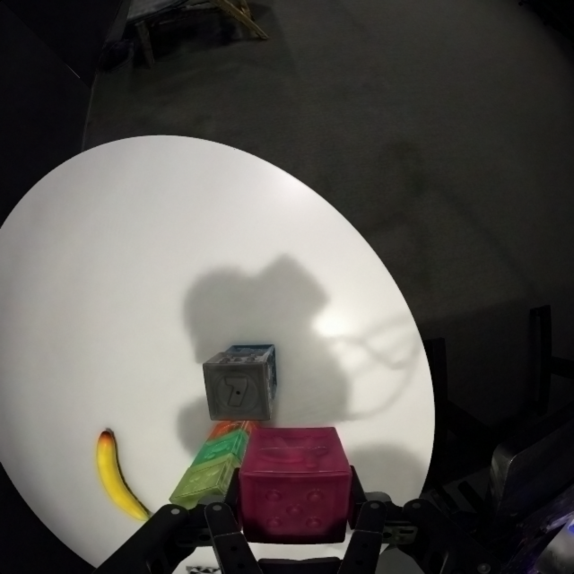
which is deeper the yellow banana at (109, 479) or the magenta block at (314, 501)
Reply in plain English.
the yellow banana
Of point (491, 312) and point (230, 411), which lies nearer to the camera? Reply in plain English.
That's point (230, 411).
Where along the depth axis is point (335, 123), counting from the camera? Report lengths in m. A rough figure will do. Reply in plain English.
Roughly 1.09 m from the viewpoint.
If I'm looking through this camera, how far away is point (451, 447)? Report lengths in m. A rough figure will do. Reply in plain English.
1.01 m.
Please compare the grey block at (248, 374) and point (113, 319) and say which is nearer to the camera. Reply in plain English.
Closer: the grey block at (248, 374)
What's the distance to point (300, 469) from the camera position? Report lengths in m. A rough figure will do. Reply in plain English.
About 0.12 m from the camera.
